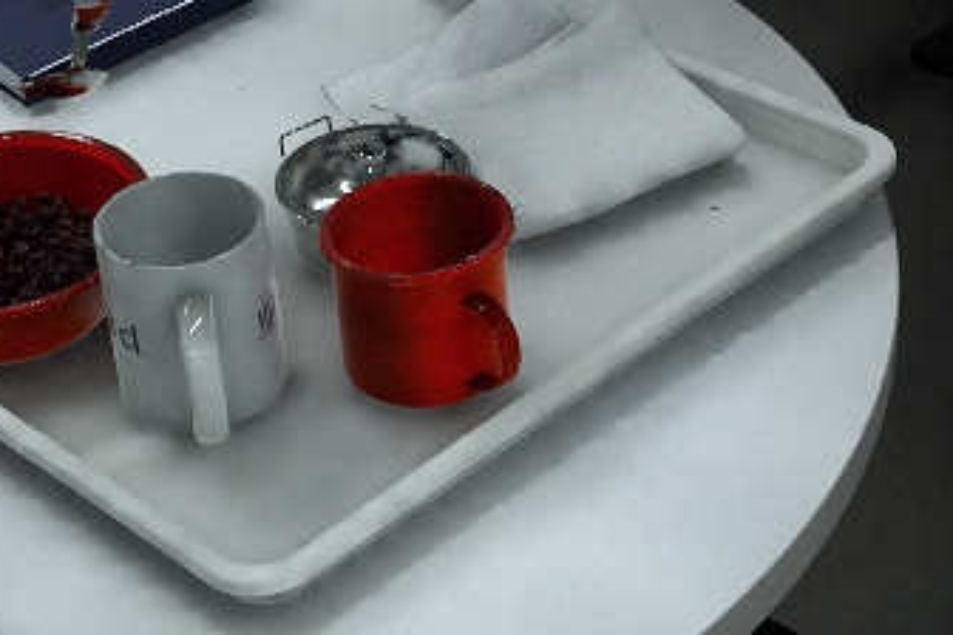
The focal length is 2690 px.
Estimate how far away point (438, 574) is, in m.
1.190
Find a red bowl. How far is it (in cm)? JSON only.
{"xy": [75, 171], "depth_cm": 138.8}
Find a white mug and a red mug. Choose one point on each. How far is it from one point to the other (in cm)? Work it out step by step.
White mug: at (219, 270), depth ~ 122.2 cm
Red mug: at (407, 330), depth ~ 123.7 cm
Difference in the image plane ~ 9.0 cm
Depth difference = 123.7 - 122.2 = 1.5 cm
Straight-line distance = sqrt(difference in the image plane**2 + depth difference**2) = sqrt(9.0**2 + 1.5**2) = 9.1 cm
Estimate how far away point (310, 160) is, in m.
1.370
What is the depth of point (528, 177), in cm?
136.2
